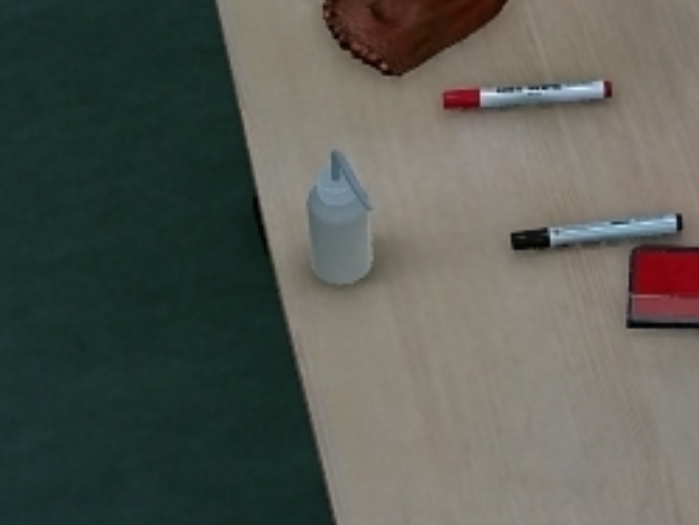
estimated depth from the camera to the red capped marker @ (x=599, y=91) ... 2.64 m.
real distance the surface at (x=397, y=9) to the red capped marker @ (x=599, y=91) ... 0.20 m.
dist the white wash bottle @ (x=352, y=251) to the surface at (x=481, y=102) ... 0.23 m.
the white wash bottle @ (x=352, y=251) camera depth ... 2.49 m.
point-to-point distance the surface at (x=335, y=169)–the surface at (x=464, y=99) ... 0.23 m.
